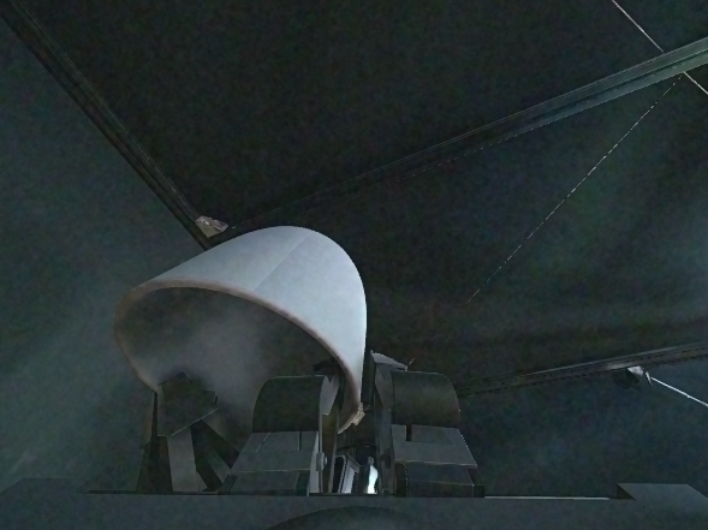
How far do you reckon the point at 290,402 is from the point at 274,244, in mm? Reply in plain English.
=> Looks like 77 millimetres.
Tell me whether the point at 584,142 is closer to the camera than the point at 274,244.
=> No.
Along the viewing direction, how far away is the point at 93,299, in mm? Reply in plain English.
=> The depth is 229 millimetres.
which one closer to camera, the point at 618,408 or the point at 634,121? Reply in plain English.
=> The point at 634,121 is closer to the camera.
